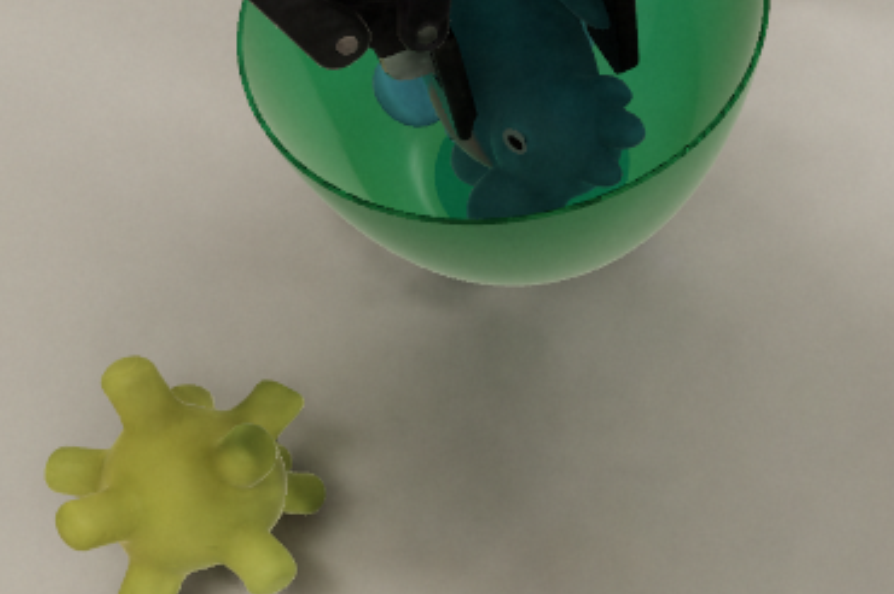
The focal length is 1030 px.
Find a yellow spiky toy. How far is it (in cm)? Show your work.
Pixel: (218, 472)
Endpoints: (55, 513), (289, 454)
Size in the image = sqrt((289 - 55)^2 + (513 - 454)^2) = 241 px
True size ≈ 6.2 cm
Distance from the camera = focal length * true size / size in the image = 1030 * 6.2 / 241 = 26.5 cm
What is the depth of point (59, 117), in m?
0.399
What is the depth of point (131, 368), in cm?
26.8
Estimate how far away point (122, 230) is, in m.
0.373
